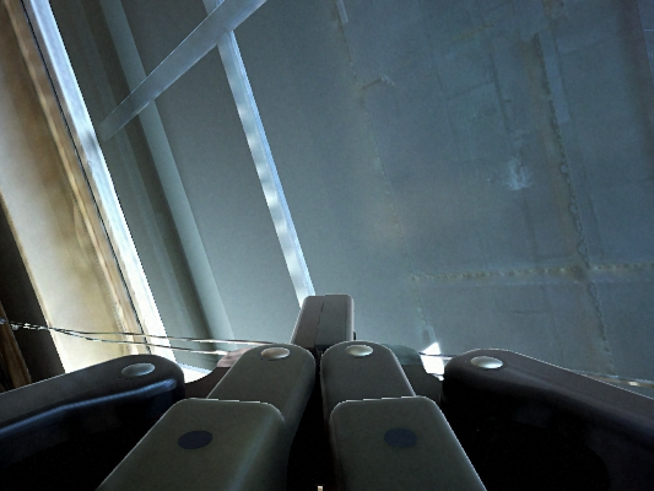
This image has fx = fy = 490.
(1) Nearer to camera: pixel (x=44, y=147), or pixel (x=396, y=379)?
Solution: Pixel (x=396, y=379).
(2) Looking at this photo, what's the depth of pixel (x=258, y=355)?
Solution: Approximately 7.5 cm.
(3) Who is nearer to the camera, pixel (x=4, y=152) or pixel (x=244, y=393)?
Solution: Pixel (x=244, y=393).
(4) I'd like the distance from the camera to pixel (x=367, y=379).
Solution: Approximately 6.6 cm.
(5) Find the distance between pixel (x=60, y=81) and the camera.
Solution: Approximately 48.8 cm.
(6) How far does pixel (x=367, y=379) sit from pixel (x=244, y=393)?
Solution: Approximately 1.6 cm.
